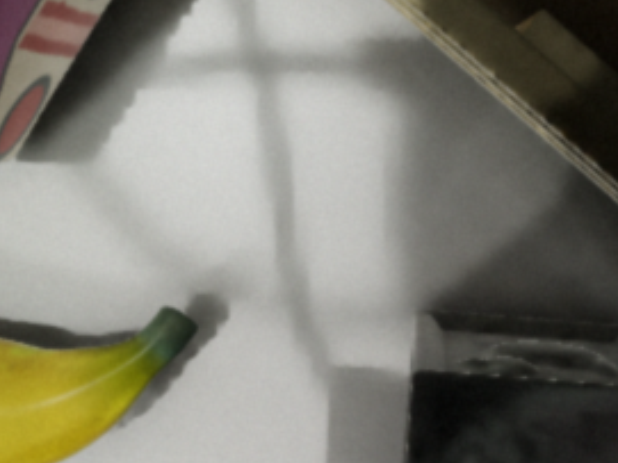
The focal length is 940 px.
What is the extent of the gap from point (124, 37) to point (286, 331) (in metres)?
0.080

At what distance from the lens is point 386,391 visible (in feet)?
0.759

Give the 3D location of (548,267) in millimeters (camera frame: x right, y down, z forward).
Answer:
(58, 9, 223)

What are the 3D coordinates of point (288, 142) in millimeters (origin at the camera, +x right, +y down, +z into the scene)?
(-5, -21, 225)

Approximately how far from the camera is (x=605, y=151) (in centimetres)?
16.6

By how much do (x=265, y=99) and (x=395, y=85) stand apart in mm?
31

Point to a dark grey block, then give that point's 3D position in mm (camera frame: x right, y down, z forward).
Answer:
(591,425), at (54, 37, 175)

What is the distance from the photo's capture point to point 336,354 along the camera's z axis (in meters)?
0.231

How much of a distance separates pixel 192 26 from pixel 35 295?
7.8 cm

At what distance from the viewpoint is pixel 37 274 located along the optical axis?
0.778 ft

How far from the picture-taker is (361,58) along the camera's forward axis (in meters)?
0.221

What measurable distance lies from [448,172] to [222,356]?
0.072m

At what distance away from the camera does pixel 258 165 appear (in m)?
0.227

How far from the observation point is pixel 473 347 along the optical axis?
8.07 inches

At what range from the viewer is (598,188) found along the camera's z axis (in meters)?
0.219
